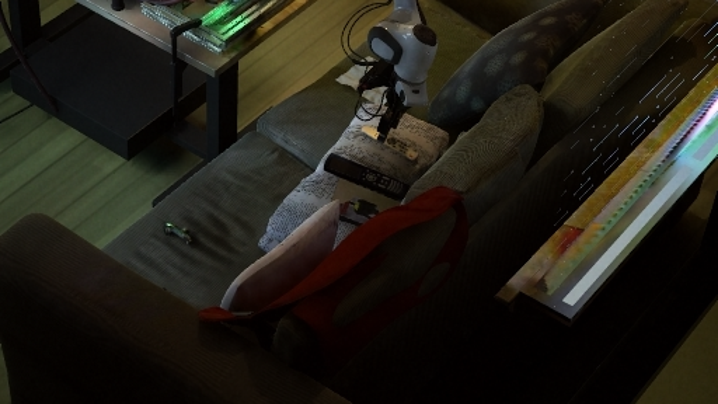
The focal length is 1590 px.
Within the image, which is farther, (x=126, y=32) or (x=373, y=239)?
(x=126, y=32)

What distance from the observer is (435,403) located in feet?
13.13

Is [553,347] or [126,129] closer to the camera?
[553,347]

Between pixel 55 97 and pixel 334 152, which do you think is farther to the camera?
pixel 55 97

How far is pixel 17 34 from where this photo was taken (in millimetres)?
5195

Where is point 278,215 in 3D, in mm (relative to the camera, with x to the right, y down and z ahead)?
(-206, 34, 4071)

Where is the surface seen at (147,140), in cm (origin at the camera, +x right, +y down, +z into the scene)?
(-65.2, -18.9, 491.4)

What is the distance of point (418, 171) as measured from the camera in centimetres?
422.0

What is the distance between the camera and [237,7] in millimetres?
4363

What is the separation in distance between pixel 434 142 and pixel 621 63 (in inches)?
21.41

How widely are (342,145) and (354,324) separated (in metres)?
0.86

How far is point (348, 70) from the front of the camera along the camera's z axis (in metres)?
4.68

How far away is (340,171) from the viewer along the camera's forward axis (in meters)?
4.13

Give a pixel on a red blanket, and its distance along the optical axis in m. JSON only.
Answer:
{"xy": [338, 279], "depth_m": 3.474}

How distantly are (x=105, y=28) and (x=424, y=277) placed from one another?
1.92 meters

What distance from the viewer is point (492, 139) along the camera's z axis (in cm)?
394.3

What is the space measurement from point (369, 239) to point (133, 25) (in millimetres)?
1134

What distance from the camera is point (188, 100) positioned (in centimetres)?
500.0
